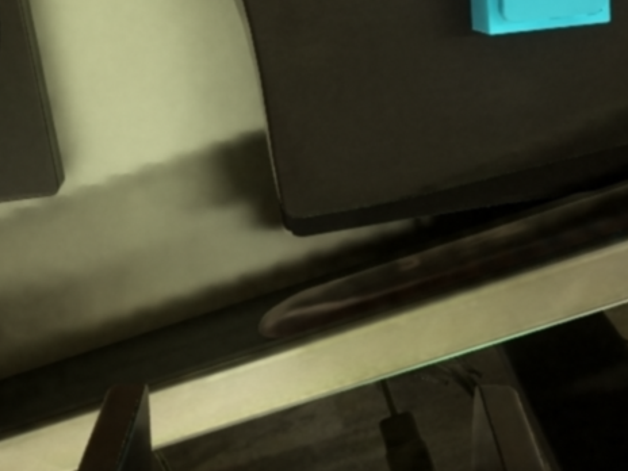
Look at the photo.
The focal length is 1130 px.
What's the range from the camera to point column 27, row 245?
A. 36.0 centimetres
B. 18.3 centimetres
A.

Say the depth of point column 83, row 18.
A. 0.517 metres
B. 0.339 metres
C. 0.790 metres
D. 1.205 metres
B.

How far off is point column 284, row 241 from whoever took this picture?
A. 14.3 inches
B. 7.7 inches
A.

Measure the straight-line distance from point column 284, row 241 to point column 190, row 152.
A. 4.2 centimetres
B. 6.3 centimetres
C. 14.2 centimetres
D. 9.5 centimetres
A.

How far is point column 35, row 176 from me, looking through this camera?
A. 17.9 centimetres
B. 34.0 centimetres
B.

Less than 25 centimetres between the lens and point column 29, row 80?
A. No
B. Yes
A.

